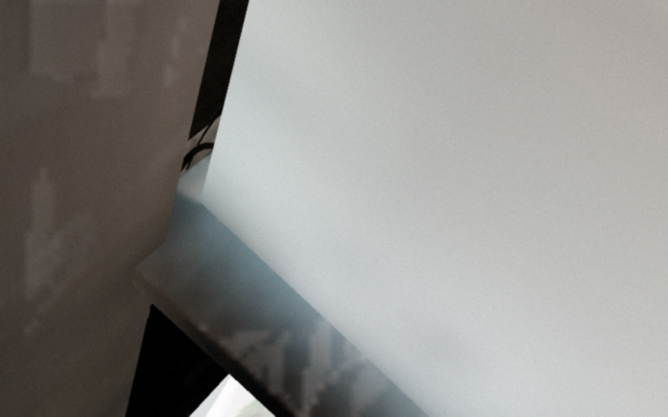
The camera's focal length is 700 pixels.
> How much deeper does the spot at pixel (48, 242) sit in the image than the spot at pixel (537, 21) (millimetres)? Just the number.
91
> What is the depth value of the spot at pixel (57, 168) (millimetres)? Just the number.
285
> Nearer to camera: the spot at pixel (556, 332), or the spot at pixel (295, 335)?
spot at pixel (556, 332)
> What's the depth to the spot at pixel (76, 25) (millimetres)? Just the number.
225
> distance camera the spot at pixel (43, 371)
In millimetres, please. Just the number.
487
